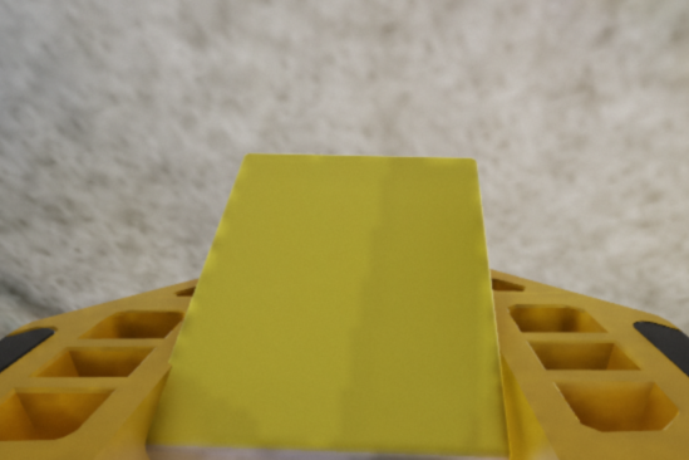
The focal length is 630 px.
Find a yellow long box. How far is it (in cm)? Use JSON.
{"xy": [318, 299], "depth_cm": 8.2}
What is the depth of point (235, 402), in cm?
7.0
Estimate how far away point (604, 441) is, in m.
0.058
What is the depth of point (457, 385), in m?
0.072
